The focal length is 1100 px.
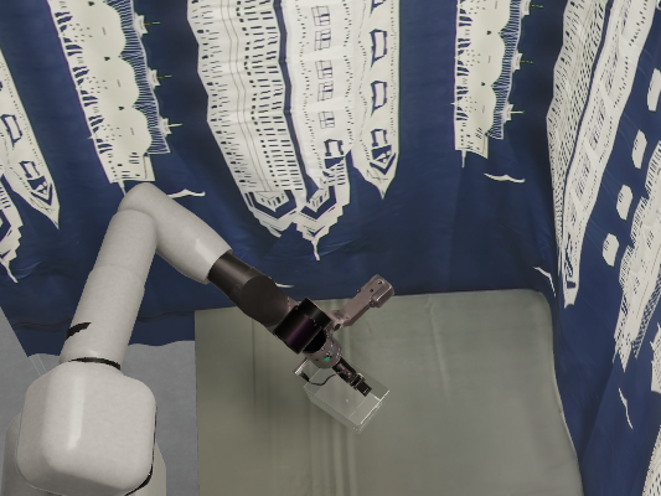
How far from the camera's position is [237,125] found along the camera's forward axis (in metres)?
1.762

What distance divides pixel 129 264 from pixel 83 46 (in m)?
0.339

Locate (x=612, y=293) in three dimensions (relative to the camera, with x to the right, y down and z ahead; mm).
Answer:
(408, 66, 1604)

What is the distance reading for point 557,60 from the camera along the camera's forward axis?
1.618m

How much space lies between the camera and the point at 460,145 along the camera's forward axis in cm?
186.4

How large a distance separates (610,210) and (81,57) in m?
0.793

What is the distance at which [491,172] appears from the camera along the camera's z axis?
1.890m

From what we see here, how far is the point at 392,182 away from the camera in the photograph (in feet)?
6.305

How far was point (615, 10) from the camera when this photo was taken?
1370 millimetres

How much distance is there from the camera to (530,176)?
1.878m

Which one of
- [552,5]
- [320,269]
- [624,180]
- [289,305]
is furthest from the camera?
[320,269]

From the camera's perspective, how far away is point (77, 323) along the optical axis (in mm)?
1631

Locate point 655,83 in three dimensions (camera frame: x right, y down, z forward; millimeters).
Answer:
(373, -189, 1269)

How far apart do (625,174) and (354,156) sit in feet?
1.776

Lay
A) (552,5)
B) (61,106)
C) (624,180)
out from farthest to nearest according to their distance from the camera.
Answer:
(61,106), (552,5), (624,180)

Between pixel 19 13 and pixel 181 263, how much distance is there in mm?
472

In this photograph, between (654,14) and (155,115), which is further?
(155,115)

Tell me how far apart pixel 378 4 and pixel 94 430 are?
2.364 feet

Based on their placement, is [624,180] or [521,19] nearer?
[624,180]

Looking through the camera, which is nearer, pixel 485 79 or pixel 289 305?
pixel 485 79

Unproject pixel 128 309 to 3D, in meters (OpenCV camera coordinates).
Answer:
(-0.305, 0.093, 1.667)

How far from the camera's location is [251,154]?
5.971 ft

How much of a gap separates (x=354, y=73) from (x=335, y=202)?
30.9 cm
